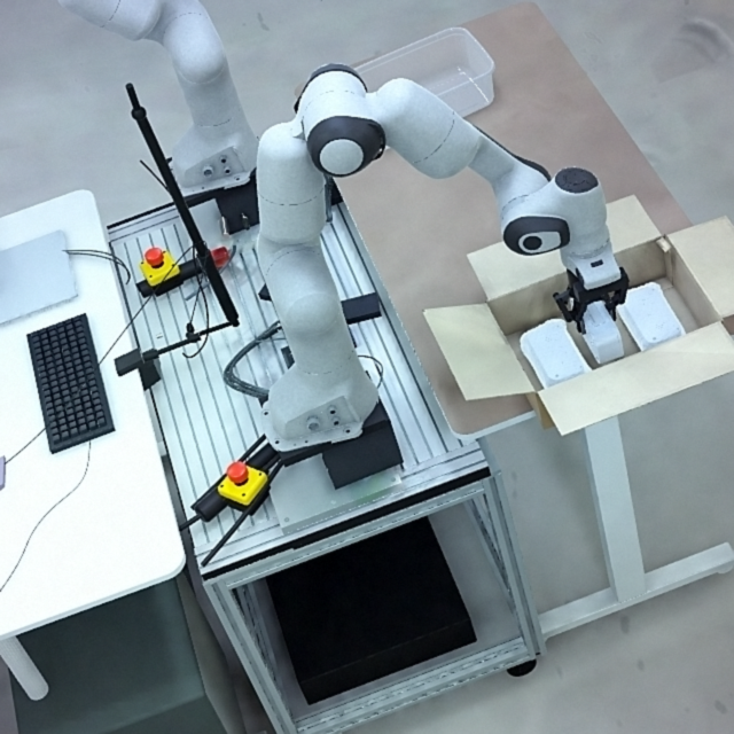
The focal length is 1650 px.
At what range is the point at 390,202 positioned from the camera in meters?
3.459

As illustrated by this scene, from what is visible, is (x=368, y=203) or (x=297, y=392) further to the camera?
(x=368, y=203)

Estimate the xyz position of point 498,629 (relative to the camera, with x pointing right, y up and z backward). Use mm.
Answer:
(285, -569, -3589)

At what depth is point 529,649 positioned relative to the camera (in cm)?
355.0

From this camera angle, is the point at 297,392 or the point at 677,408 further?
the point at 677,408

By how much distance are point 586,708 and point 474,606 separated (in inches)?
12.82

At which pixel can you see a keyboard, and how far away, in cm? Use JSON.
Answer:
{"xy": [75, 345], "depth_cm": 345.3}

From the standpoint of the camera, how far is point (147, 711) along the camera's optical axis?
323.3 cm

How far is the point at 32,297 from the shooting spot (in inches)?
142.09

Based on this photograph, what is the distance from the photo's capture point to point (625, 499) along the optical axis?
342.1cm

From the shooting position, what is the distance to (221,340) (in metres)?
3.510

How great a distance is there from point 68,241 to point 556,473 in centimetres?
129.4

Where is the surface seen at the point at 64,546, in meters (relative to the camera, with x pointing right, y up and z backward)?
(-0.568, -0.338, -3.111)

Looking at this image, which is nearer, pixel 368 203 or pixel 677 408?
pixel 368 203

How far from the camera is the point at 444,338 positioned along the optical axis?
9.672ft

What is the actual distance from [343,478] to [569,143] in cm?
89.3

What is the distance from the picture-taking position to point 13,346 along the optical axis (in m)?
3.531

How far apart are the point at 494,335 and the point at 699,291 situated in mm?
373
